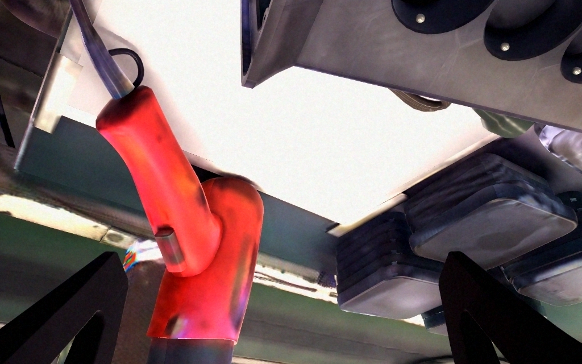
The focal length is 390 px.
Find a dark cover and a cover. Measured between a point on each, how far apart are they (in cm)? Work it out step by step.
Dark cover: at (484, 216), depth ~ 33.7 cm
Cover: at (423, 263), depth ~ 42.7 cm
Difference in the image plane ~ 6.3 cm
Depth difference = 42.7 - 33.7 = 9.0 cm
Total distance = sqrt(difference in the image plane**2 + depth difference**2) = sqrt(6.3**2 + 9.0**2) = 11.0 cm
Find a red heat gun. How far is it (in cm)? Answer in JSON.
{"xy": [223, 219], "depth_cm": 34.9}
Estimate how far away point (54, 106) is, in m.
0.302
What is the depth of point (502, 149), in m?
0.369
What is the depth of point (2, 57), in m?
0.881
